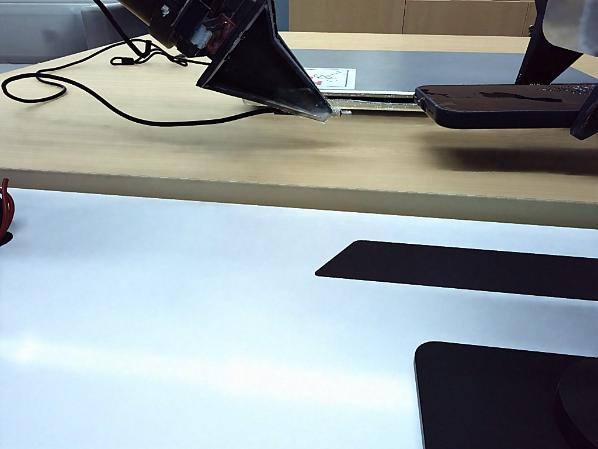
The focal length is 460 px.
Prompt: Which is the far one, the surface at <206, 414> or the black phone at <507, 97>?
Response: The black phone at <507, 97>.

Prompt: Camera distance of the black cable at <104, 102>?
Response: 32.9 cm.

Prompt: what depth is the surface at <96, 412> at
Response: 12.5 cm.

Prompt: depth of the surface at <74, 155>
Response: 30.3 cm.

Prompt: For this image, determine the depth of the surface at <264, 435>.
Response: 11.9 cm.

